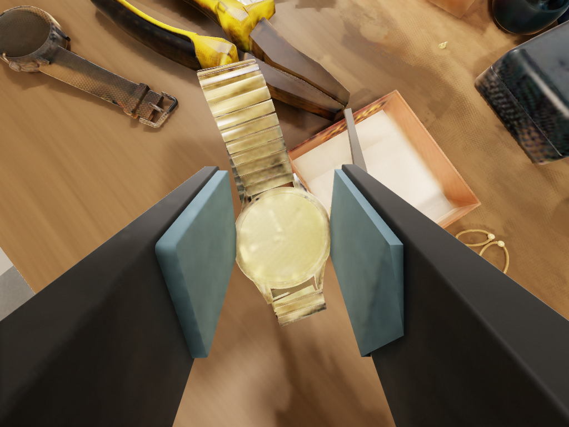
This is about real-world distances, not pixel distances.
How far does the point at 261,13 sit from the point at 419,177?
156 millimetres

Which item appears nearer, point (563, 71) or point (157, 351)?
point (157, 351)

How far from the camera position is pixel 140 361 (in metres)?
0.03

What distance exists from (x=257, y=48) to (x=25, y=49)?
6.13 inches

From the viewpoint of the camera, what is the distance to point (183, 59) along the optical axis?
0.15 metres

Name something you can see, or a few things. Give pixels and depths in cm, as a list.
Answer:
- dark strap watch [28, 31]: 15.2 cm
- grey tweezers [350, 129]: 13.7 cm
- gold stretch band watch [270, 236]: 7.4 cm

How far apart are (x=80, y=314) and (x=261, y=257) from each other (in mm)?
54

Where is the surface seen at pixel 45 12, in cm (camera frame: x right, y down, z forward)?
(-16.6, -14.0, 15.5)

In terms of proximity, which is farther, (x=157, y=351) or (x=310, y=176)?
(x=310, y=176)

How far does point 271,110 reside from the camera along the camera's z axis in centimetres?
6.5

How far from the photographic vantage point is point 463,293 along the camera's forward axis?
23mm

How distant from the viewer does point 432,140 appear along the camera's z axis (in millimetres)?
140

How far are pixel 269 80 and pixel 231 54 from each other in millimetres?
30

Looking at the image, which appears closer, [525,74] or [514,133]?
[525,74]

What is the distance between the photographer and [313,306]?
0.08m

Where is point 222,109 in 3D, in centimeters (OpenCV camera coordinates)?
(-1.8, -2.9, 6.4)

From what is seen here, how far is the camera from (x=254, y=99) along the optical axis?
6.4cm

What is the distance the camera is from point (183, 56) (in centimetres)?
15.3
